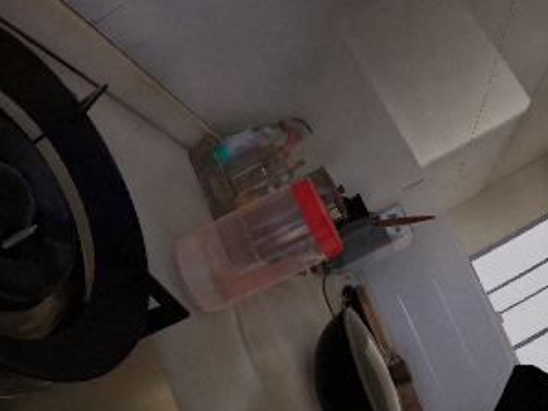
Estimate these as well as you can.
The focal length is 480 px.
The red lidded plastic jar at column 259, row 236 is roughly 9.5 cm across.
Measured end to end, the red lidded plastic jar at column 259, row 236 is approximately 15.6 cm.
